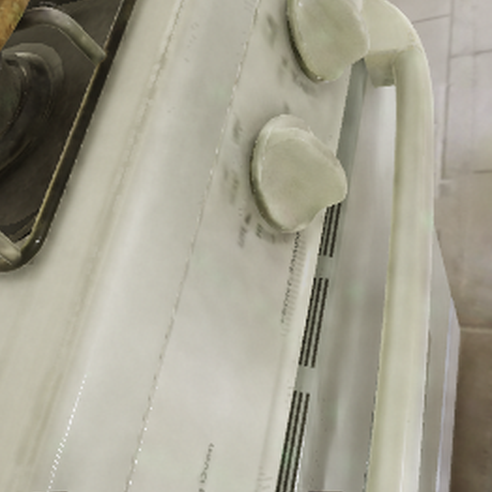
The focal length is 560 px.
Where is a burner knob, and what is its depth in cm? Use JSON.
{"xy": [276, 169], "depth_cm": 24.6}
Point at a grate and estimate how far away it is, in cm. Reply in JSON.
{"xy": [92, 94], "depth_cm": 25.0}
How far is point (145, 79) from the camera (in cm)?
24.3
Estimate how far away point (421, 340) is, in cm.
27.0
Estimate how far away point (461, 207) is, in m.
1.076
